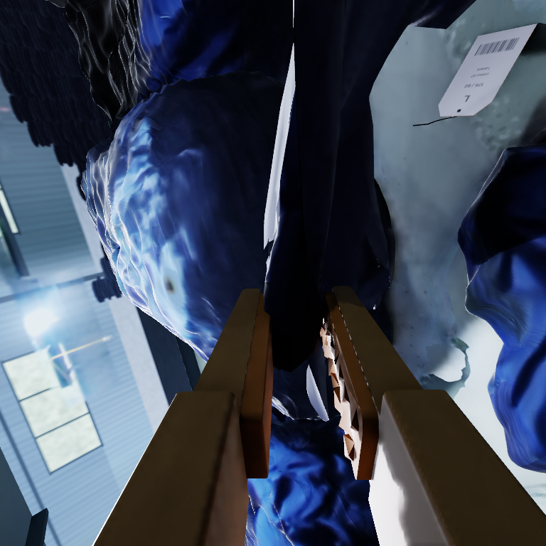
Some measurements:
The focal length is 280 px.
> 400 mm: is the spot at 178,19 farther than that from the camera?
Yes
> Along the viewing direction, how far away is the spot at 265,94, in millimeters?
The depth is 530 mm.
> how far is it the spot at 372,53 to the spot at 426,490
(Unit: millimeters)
The distance is about 166 mm.
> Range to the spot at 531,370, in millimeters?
About 363 mm from the camera.
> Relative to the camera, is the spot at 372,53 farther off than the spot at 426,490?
Yes
